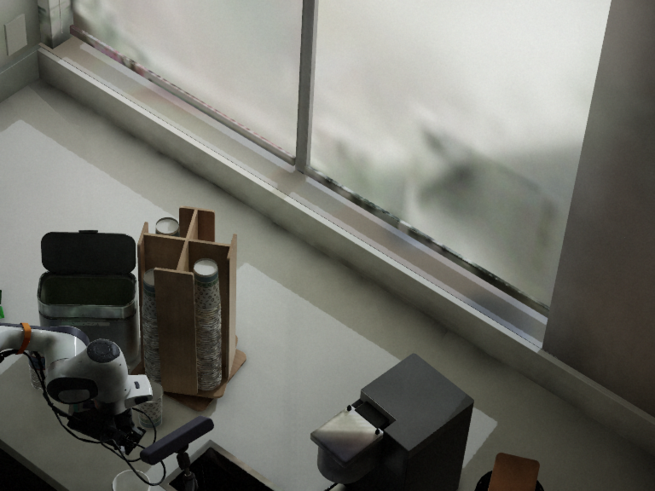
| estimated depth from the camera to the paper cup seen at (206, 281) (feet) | 13.7 |
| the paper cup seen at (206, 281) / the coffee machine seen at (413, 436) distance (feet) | 2.0 |
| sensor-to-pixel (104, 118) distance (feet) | 17.1 |
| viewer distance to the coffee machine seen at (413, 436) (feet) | 13.1 |
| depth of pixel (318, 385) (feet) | 14.8 |
